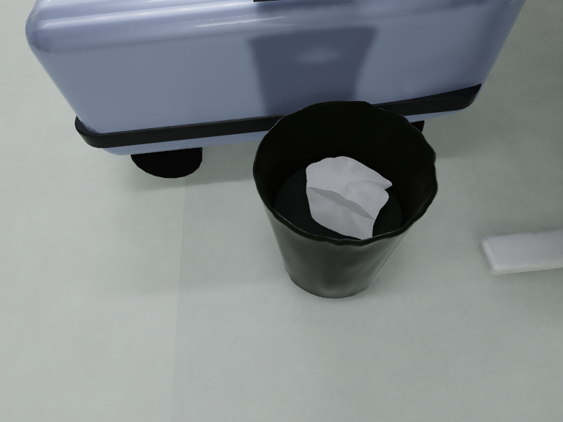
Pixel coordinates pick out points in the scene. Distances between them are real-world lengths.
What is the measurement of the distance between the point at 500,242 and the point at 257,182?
1.612 ft

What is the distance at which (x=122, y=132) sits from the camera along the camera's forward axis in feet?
2.094

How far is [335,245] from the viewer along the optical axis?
1.430 ft

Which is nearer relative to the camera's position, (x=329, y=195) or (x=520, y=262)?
(x=329, y=195)

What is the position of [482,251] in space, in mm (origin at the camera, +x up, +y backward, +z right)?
(-77, -687, 380)

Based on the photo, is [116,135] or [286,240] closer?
[286,240]

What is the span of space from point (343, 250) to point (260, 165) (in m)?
0.170

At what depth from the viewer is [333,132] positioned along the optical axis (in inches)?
23.75

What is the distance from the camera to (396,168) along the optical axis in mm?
578

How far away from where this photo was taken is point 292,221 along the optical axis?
1.933 ft

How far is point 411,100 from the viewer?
639 mm

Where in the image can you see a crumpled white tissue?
(340, 193)

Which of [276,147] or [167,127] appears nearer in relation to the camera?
[276,147]

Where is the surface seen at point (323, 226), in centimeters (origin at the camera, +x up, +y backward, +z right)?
(-2.5, -58.1, 6.7)

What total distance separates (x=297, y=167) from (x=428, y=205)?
0.250 meters

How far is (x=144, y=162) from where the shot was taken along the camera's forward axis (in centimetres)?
78.5

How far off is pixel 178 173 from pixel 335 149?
380mm

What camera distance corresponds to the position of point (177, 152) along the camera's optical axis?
0.767 meters
